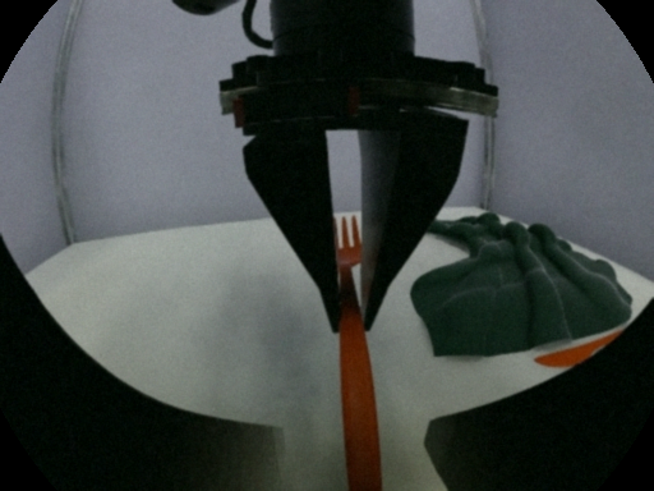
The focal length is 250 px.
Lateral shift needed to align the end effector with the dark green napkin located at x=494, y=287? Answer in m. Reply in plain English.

Maybe 0.156m right.

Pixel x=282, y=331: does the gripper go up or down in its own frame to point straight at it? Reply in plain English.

Shift down.

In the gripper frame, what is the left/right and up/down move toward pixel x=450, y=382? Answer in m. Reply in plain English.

Shift 0.065m right and 0.031m down.

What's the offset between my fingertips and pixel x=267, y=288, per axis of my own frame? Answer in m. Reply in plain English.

Go 0.068m left, 0.009m up and 0.181m forward.

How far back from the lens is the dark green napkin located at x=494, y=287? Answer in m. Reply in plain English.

It's about 0.208m away.

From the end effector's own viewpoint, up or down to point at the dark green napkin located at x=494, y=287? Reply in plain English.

Up in the wrist-cam view.

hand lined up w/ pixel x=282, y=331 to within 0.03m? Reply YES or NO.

NO

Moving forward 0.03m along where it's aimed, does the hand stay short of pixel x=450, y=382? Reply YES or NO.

YES

